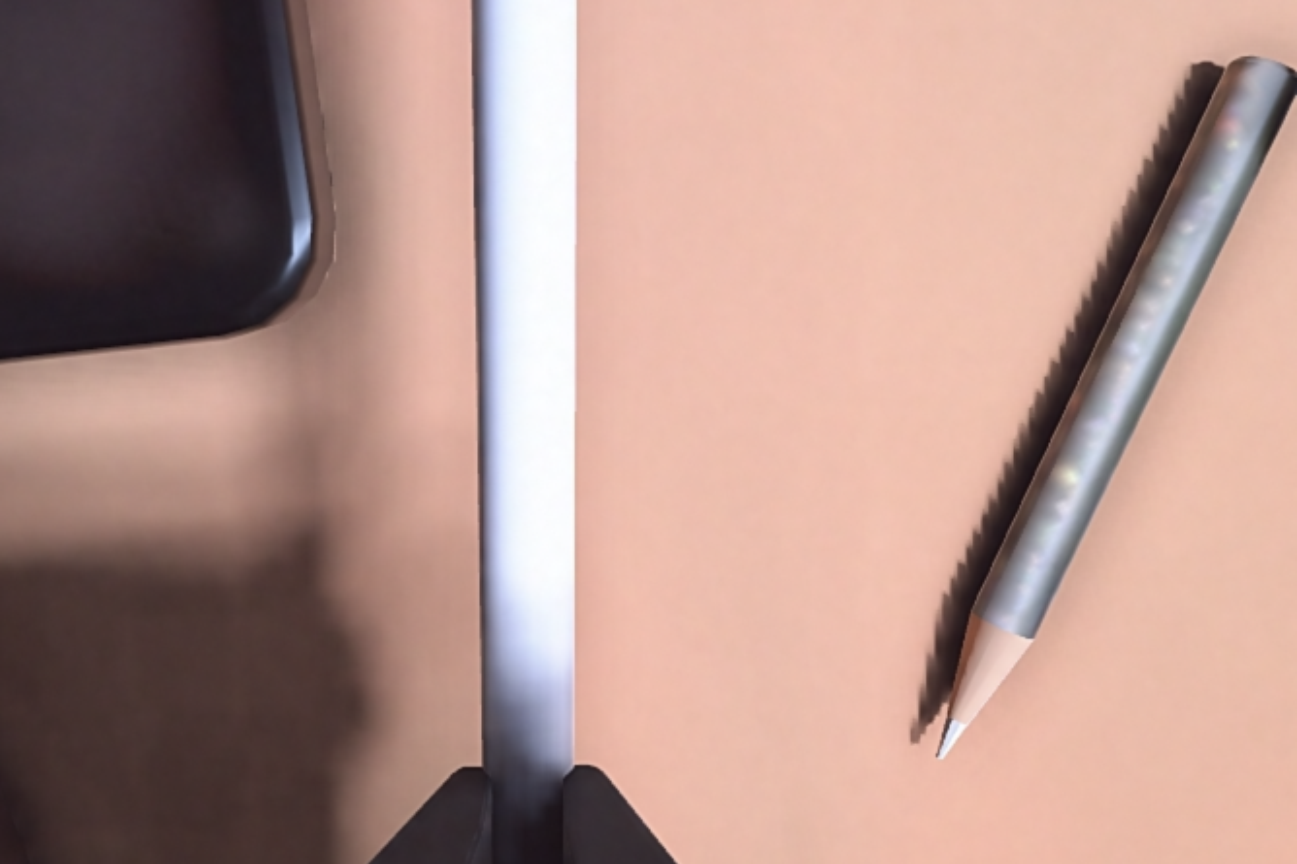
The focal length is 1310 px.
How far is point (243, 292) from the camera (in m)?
0.13
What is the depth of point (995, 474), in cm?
14.8
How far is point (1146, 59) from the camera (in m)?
0.14
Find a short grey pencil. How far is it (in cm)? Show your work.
Position in the image: (1235, 134)
Edges: (941, 759), (1270, 60)
Size in pixels = √((1270 − 941)² + (759 − 60)²) = 773 px
Physical size ≈ 8.0 cm
Depth = focal length × physical size / size in pixels = 1310 × 8.0 / 773 = 13.6 cm
